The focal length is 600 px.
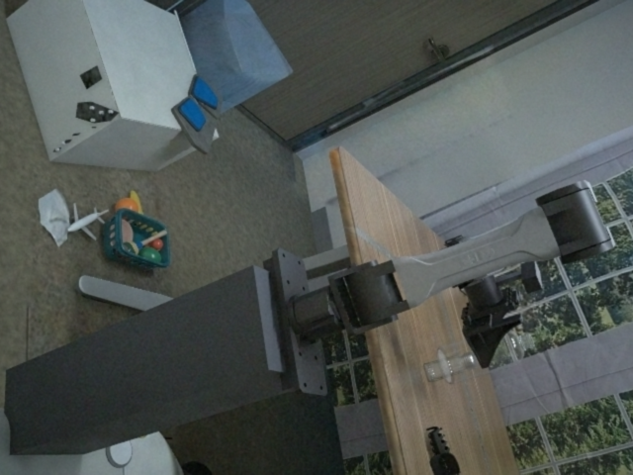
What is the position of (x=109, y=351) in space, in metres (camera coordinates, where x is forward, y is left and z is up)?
(0.878, 0.305, -0.168)

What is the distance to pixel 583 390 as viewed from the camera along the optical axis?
59.76 inches

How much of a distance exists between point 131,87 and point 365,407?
1.161 meters

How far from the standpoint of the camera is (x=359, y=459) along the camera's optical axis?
1776 millimetres

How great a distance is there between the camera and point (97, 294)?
1638 millimetres

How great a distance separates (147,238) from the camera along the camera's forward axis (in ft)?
6.086

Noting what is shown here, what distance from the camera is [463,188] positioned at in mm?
2758

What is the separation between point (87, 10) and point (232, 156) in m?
1.087

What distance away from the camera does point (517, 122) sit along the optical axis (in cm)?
272.6

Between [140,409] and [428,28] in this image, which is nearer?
[140,409]

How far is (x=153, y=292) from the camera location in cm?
188.4

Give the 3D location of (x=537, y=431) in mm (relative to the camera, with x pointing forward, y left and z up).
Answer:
(1547, -570, -501)

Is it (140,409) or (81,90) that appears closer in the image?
(140,409)

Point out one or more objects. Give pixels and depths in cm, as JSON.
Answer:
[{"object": "large white box", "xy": [91, 76], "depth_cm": 162.5}, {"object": "basket", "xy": [158, 228], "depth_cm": 191.1}, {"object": "toy plane", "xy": [76, 226], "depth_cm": 165.9}, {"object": "white paper", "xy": [54, 213], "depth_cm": 164.5}, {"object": "black hair clip", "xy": [444, 462], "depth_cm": 104.3}]

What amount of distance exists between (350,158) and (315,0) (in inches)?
54.66

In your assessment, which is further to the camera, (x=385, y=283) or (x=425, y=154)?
(x=425, y=154)

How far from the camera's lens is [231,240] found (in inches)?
94.22

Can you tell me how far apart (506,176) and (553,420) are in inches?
53.98
